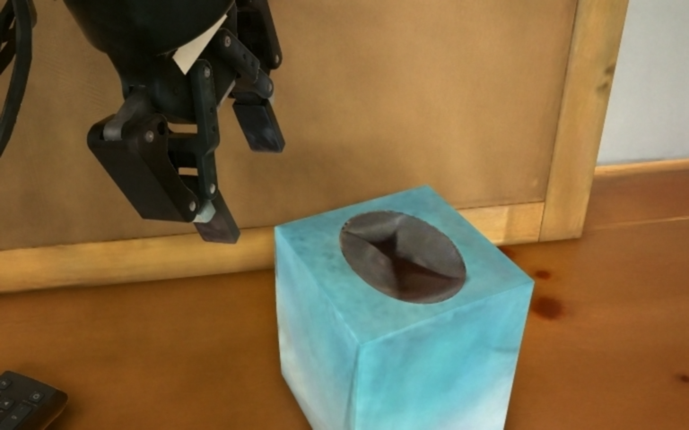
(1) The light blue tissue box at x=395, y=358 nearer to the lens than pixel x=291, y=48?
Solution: Yes
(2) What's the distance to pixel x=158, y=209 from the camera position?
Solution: 32.4 cm
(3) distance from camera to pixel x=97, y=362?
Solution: 50.2 cm
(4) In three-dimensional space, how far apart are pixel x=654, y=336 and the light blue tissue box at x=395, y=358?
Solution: 27.0 cm
